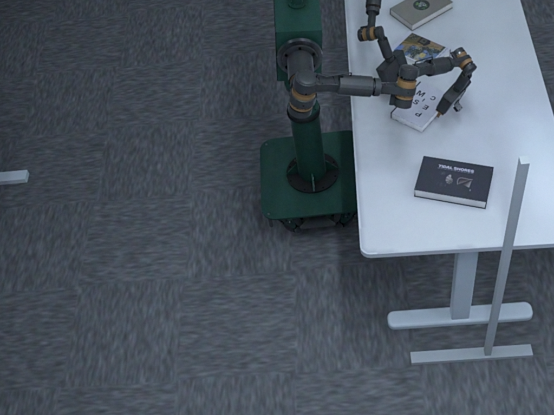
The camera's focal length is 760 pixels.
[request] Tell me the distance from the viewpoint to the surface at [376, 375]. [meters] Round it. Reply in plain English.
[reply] In this image, the depth of the surface at [376, 375] is roughly 3.2m.
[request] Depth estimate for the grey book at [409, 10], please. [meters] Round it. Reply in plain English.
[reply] The distance between the lens and the grey book at [409, 10] is 3.5m.
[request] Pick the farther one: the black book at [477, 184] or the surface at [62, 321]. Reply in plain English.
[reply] Ranking the black book at [477, 184] and the surface at [62, 321] by depth, the farther comes out as the surface at [62, 321].
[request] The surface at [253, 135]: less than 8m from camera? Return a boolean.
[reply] true
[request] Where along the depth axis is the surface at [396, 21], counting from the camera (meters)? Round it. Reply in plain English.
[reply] From where the picture was taken, the surface at [396, 21] is about 3.5m away.
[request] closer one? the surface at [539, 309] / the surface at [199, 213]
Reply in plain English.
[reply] From the camera's viewpoint, the closer of the surface at [539, 309] and the surface at [199, 213] is the surface at [539, 309].
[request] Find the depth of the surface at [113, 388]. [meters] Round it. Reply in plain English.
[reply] Along the camera's viewing axis, the surface at [113, 388] is 3.3m out.
